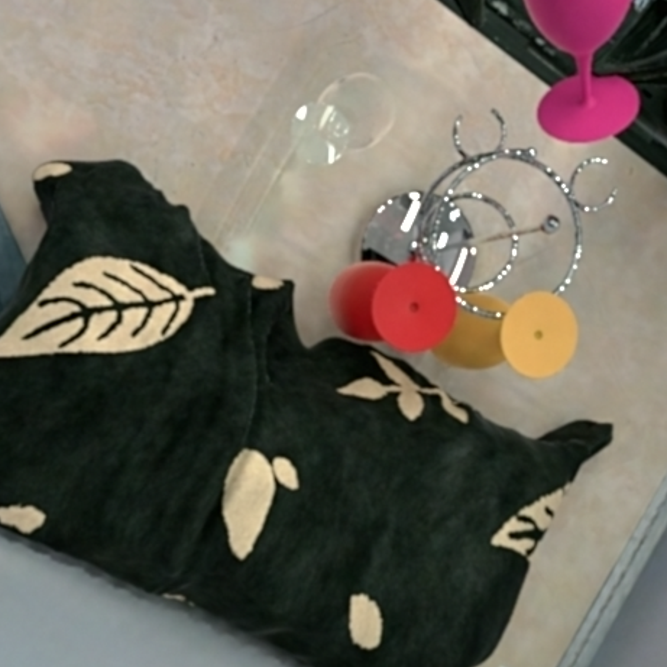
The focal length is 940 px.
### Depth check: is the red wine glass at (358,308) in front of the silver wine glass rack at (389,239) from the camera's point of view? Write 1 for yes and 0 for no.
1

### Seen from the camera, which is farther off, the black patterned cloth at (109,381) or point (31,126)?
point (31,126)

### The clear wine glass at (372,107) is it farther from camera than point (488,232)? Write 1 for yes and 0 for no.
0

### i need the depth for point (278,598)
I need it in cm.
87.2

